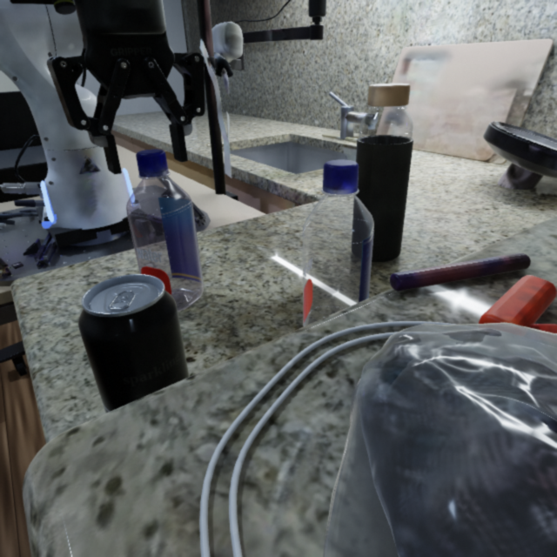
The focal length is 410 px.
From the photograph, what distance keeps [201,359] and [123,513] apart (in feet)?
0.856

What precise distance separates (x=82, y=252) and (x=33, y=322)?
31.6cm

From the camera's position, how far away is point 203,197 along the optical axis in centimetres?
106.3

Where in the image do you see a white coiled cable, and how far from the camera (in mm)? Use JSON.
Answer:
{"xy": [203, 515], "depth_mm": 144}

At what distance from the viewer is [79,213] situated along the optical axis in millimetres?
754

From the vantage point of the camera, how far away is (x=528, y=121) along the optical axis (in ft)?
3.537

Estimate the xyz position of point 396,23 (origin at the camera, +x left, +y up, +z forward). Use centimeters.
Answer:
(-37.9, 81.7, 131.7)

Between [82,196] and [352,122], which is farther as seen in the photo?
[352,122]

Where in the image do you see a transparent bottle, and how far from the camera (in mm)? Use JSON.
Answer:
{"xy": [172, 221], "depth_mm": 433}

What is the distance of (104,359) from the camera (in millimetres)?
268

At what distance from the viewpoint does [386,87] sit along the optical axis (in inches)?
19.18

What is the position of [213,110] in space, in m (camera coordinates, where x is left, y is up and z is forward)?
(0.155, 0.402, 0.978)

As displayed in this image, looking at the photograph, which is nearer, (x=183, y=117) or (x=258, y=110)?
(x=183, y=117)

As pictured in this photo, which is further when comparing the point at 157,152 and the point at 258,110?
the point at 258,110

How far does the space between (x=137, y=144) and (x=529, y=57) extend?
158.6 cm

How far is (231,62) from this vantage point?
1.054 meters

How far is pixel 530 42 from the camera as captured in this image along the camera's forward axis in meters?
1.014

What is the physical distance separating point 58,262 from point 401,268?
582 mm

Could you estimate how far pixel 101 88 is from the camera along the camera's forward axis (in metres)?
0.394
